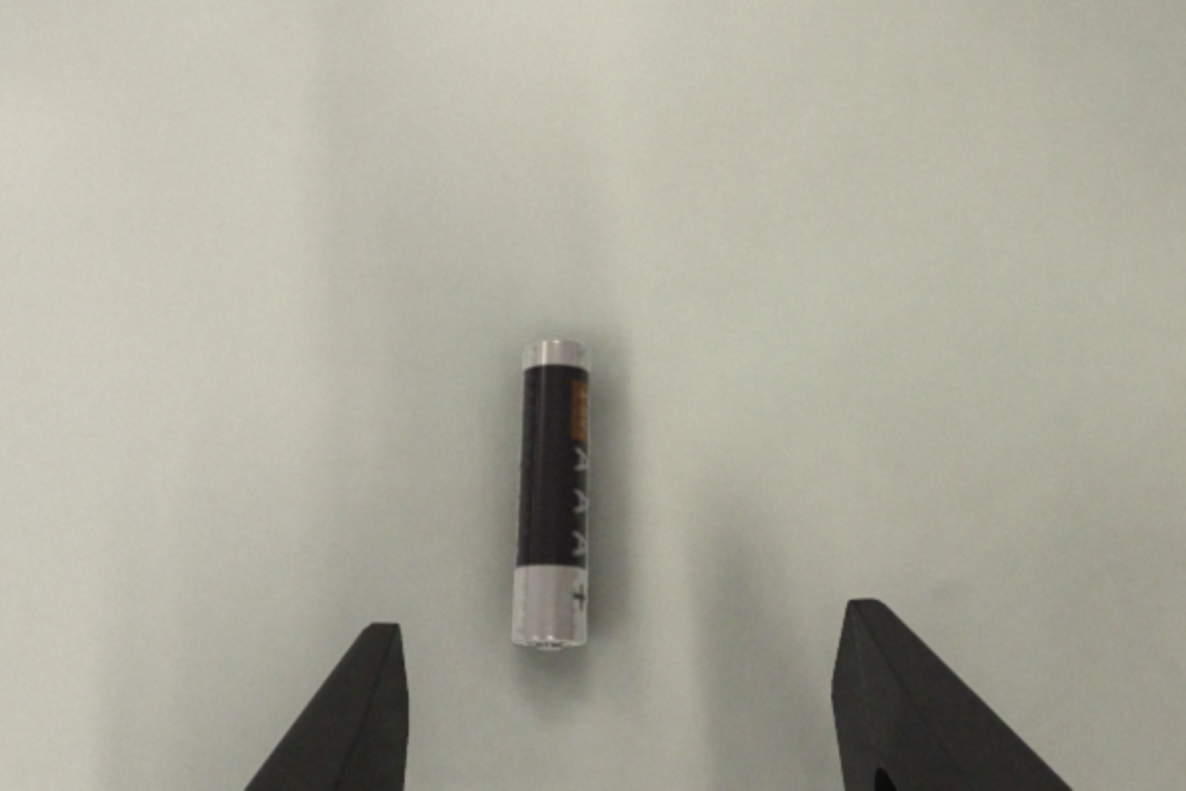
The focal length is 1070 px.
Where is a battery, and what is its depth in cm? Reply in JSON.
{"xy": [559, 431], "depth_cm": 15.3}
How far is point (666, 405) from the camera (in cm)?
16.5
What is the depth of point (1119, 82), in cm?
18.7
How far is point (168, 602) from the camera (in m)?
0.154
